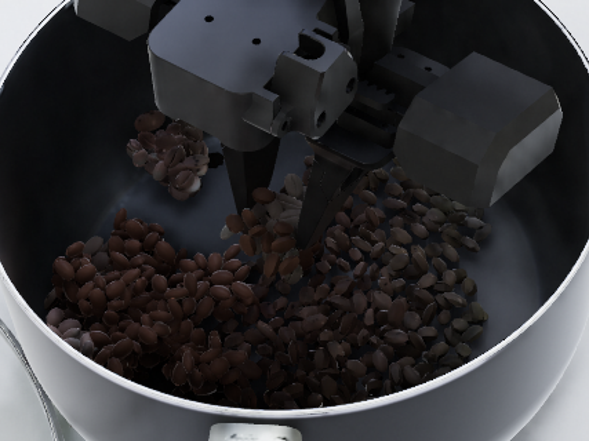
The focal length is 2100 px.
Which of these is closer to the viewer: the pot beans at pixel (360, 334) or the spot at (300, 54)?
spot at (300, 54)
Which of these is closer to the viewer: the spot at (286, 415) or the spot at (93, 292)?
spot at (286, 415)
Which of these is closer to the viewer: the spot at (211, 430) or the spot at (112, 306)?
spot at (211, 430)
Along the viewing direction, how far away is the spot at (75, 309)? Answer in mm. Just the number.
866
